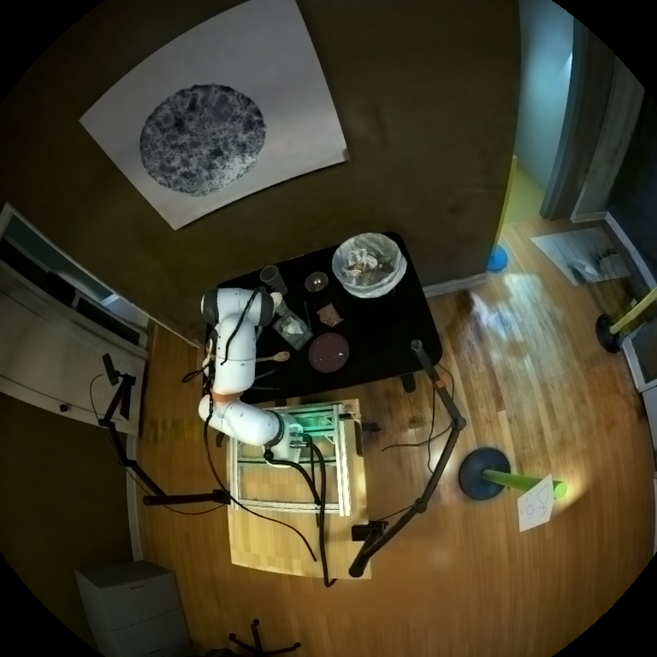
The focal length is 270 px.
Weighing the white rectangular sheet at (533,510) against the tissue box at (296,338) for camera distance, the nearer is the white rectangular sheet.
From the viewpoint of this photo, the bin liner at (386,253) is 112 centimeters away.
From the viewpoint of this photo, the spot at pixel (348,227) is 139 centimeters away.
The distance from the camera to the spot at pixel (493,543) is 112 centimeters.
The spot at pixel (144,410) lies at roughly 232 centimeters from the camera.
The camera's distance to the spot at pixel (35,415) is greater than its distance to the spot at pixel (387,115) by 35 centimeters.
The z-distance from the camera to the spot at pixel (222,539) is 157 centimeters.
